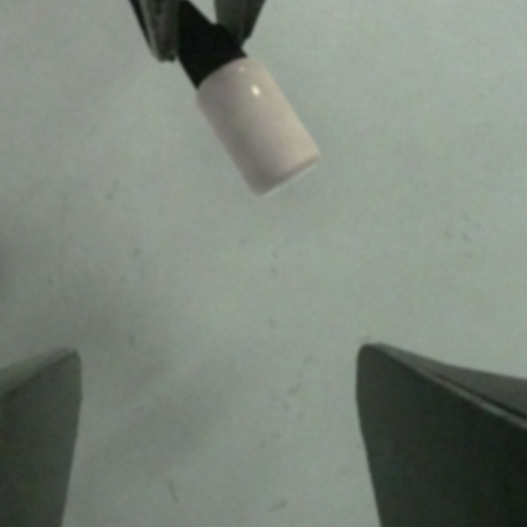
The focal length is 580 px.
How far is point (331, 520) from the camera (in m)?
0.167
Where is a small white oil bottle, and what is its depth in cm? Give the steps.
Position in the image: (240, 99)
Opposite edges: (218, 68), (291, 181)
Size in pixels = sqrt((291 - 218)^2 + (181 - 68)^2) = 135 px
Physical size: about 3.3 cm
Distance from the camera = focal length * physical size / size in pixels = 580 * 3.3 / 135 = 14.2 cm
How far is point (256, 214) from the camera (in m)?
0.208
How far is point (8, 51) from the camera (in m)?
0.260
